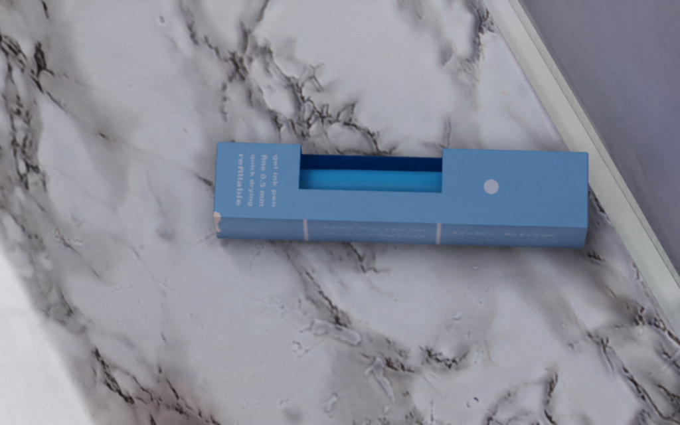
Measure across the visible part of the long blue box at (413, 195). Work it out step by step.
Actual size ≈ 16.5 cm
Opposite edges: (214, 190), (588, 200)
Size in pixels = √((588 − 214)² + (200 − 190)²) = 374 px
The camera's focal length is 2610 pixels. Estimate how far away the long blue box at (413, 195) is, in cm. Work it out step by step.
Distance from the camera = focal length × actual size / size in pixels = 2610 × 16.5 / 374 = 115.1 cm
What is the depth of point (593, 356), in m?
1.161
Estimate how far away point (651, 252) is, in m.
1.189
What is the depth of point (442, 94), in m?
1.202
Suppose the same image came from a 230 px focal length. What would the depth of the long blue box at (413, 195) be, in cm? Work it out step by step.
Distance from the camera = focal length × actual size / size in pixels = 230 × 16.5 / 374 = 10.1 cm
